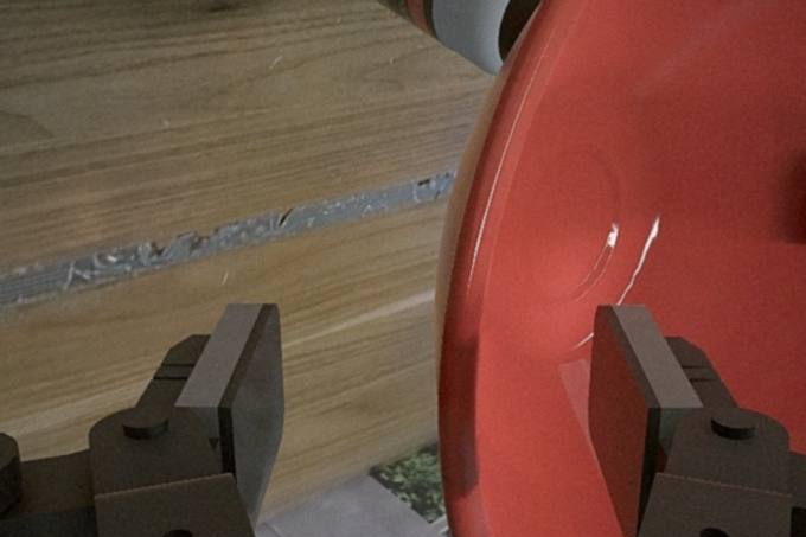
lateral gap from the jaws to the spot at pixel x=267, y=149:
left: 8.9 centimeters
lateral gap from the jaws to the spot at pixel x=639, y=119:
right: 4.5 centimeters
lateral gap from the jaws to the spot at pixel x=223, y=45:
left: 10.1 centimeters
depth reading for the spot at pixel x=267, y=149:
57.9 centimeters
the spot at pixel x=639, y=119 height off gripper centerline, wrist view:
up: 2.1 centimeters
remaining end effector advance to the spot at pixel x=223, y=45:
39.4 centimeters
the spot at pixel x=639, y=119 approach depth from fingertips:
8.5 centimeters
